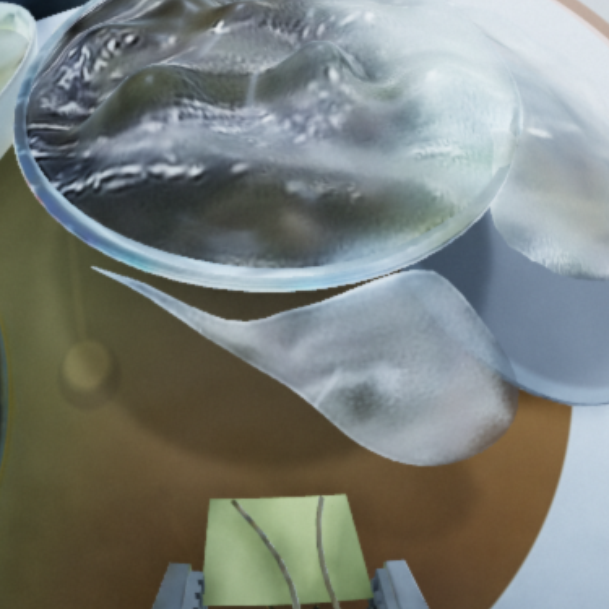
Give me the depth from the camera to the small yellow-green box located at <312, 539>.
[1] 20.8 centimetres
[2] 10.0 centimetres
2
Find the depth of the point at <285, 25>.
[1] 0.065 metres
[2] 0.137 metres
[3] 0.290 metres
2
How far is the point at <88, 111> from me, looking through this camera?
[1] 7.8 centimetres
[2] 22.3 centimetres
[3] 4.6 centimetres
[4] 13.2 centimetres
4
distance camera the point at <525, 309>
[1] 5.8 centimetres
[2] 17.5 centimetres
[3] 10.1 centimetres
2
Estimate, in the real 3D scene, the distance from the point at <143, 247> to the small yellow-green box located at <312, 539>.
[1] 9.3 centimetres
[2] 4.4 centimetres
1
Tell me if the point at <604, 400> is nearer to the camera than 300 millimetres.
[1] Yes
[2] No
1
